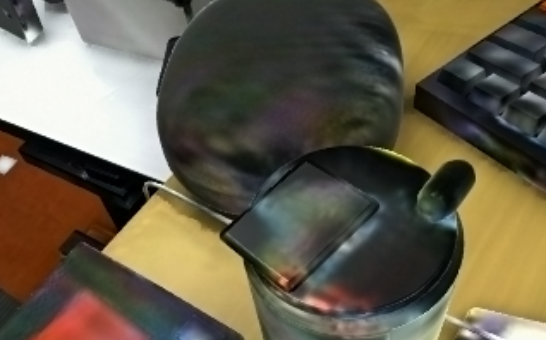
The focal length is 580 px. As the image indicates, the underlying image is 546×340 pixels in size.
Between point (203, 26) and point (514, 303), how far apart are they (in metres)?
0.267

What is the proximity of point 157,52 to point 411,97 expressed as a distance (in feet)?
1.108

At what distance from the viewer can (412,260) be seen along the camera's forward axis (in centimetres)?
20.6

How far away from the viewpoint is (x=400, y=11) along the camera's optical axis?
0.515 m

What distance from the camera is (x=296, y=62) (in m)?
0.377

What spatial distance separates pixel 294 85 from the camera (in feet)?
1.193

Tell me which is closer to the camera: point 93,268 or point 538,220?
point 93,268

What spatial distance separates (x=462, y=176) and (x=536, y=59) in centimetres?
23.1

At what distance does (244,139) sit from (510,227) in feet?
0.548

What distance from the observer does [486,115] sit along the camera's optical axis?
395 mm

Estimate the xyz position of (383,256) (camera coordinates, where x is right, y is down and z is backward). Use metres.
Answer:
(0.038, 0.031, -0.208)

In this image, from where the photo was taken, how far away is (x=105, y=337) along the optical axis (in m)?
0.283

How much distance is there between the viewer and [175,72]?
394 millimetres

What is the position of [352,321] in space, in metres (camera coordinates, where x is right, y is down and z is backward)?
(0.026, 0.051, -0.197)

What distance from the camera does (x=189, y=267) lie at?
36.8 centimetres
